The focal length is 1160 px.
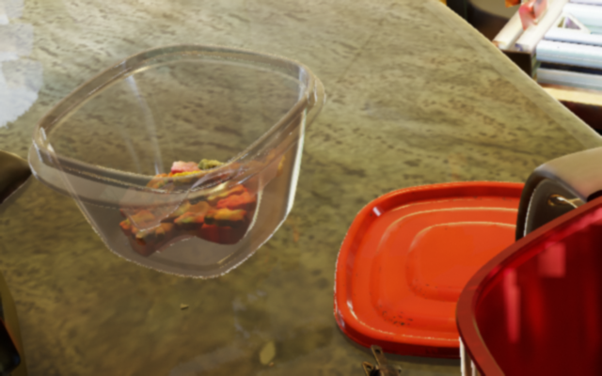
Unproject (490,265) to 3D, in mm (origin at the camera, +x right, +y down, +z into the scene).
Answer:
(46, 19, 281)

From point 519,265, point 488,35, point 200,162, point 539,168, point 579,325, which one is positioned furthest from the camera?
point 488,35

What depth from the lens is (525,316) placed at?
0.971 ft

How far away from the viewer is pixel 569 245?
299 millimetres

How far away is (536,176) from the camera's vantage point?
0.342m

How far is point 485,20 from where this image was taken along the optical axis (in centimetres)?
113.4

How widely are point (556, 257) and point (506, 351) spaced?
0.027 meters

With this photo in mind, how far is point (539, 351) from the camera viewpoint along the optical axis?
306 mm

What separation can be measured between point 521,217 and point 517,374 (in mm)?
75

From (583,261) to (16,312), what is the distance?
455mm

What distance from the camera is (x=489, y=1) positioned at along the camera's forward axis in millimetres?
1145

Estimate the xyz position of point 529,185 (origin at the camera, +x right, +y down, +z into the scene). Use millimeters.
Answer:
(69, -1, 350)

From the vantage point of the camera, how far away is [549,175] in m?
0.331

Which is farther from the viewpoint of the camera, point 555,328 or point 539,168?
point 539,168

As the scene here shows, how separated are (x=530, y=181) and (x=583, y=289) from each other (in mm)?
48

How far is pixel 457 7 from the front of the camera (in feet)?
3.781

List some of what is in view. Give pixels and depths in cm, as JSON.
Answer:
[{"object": "clear container", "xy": [99, 121], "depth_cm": 74.3}]

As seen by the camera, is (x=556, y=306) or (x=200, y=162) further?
(x=200, y=162)
